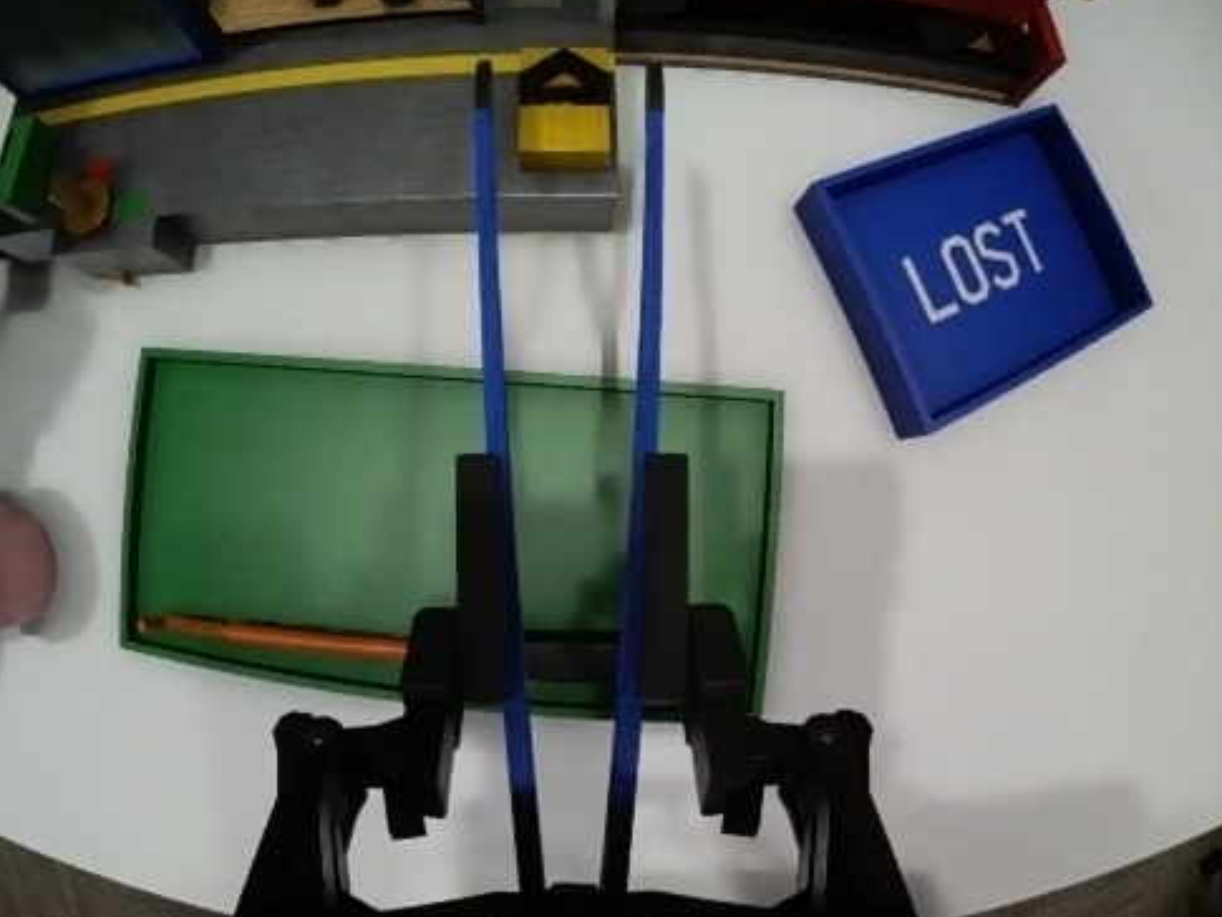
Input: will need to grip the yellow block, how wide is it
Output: 3.0 centimetres
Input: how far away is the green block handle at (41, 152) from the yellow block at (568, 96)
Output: 19.0 centimetres
